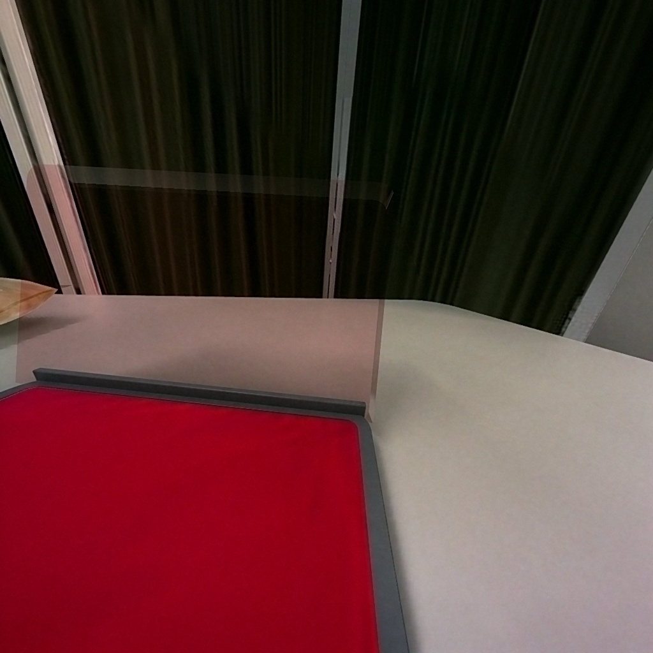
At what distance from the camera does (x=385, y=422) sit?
7.8 centimetres

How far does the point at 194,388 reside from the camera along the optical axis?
0.070m

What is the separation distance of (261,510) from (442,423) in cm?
7.1

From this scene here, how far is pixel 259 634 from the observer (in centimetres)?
2.7

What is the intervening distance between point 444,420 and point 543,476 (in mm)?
28

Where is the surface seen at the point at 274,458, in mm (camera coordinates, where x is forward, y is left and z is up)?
(51, 13, -34)

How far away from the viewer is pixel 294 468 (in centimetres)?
4.9

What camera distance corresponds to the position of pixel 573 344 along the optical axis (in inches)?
7.13

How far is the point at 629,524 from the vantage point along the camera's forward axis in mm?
51

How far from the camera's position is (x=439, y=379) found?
0.361ft

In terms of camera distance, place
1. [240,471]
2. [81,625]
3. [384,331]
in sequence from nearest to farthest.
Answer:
[81,625] < [240,471] < [384,331]

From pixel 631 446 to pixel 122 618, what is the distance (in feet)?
0.493

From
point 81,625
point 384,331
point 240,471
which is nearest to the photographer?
point 81,625

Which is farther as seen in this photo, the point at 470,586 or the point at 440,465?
the point at 440,465

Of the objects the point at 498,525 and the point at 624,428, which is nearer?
the point at 498,525

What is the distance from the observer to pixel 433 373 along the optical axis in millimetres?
116

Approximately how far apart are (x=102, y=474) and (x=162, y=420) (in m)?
0.016

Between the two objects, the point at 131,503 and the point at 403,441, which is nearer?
the point at 131,503

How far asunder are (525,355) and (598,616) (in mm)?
154

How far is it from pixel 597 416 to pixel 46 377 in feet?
0.743

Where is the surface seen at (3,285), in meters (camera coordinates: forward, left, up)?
(0.125, 0.202, 0.026)

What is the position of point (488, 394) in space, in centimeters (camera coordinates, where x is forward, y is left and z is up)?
(10.0, -8.1, -3.4)

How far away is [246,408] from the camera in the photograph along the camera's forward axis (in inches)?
2.68
